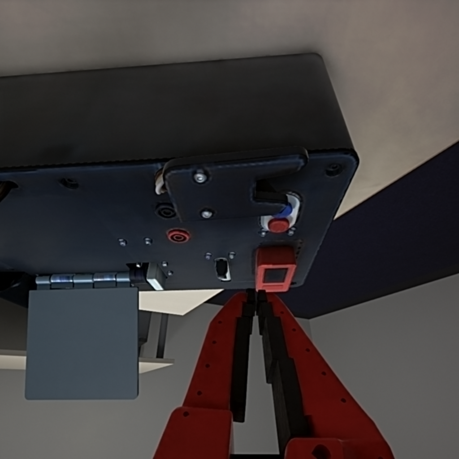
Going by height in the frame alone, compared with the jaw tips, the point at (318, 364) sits lower.
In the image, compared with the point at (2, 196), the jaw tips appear lower.
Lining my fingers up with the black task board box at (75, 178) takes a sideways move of 6.5 cm to the left.
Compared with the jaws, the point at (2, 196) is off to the left.
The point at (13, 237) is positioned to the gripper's left.
